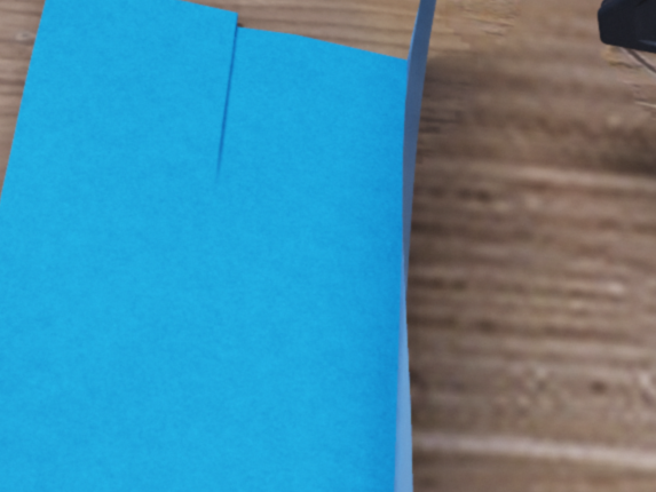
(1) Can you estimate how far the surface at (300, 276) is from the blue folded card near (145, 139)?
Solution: 2.8in
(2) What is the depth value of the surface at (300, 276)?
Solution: 13.2in
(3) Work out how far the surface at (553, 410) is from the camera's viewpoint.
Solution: 12.9in
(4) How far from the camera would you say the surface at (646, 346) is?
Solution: 13.5in
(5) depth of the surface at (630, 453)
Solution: 12.8in
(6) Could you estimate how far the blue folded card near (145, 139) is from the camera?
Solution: 13.6in
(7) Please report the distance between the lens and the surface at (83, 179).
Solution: 13.2in
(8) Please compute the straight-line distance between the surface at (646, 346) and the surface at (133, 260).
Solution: 7.1in
